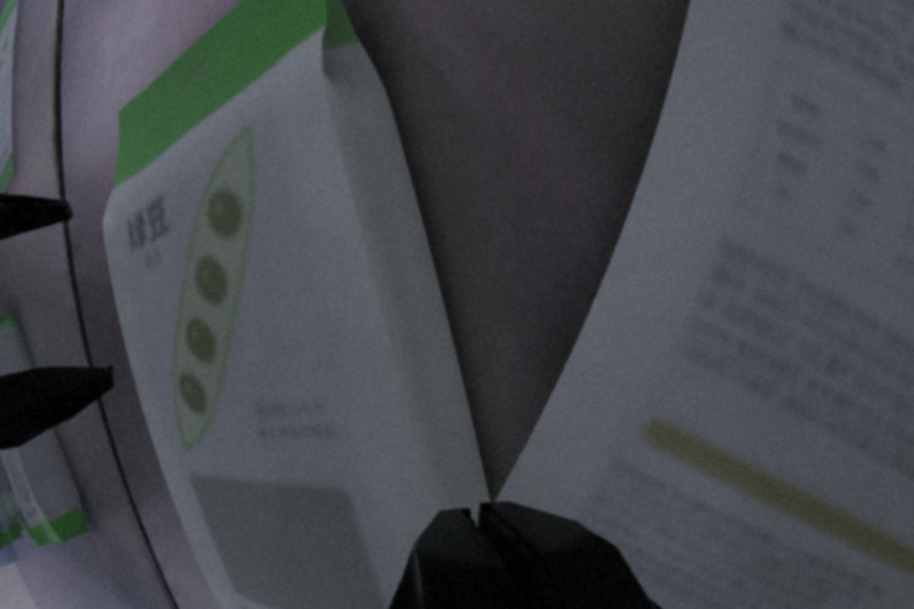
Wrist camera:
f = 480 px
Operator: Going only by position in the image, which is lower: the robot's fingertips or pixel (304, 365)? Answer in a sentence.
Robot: In the image, the robot's fingertips appear lower than pixel (304, 365).
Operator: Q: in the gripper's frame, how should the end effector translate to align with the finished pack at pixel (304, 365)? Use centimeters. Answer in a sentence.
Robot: Lining the jaws up with the finished pack at pixel (304, 365) requires a translation of 3.5 cm left and 0.5 cm up.
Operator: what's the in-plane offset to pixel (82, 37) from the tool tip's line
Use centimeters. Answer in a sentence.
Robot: The in-plane displacement between the gripper axis and pixel (82, 37) amounts to 23.1 cm left and 18.5 cm up.
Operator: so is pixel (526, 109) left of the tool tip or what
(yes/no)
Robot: no
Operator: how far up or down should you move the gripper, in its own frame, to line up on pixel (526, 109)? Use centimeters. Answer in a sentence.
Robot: In the wrist camera image, the vertical offset of pixel (526, 109) from the gripper's pointing line is 7.4 cm up.
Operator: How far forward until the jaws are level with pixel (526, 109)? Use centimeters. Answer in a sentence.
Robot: Depth-wise, along the approach, pixel (526, 109) lies in front of the fingers by 6.5 cm.
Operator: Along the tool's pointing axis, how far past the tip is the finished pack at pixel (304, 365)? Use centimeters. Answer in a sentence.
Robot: Along the tool axis, the finished pack at pixel (304, 365) sits beyond the tool tip by 6.0 cm.
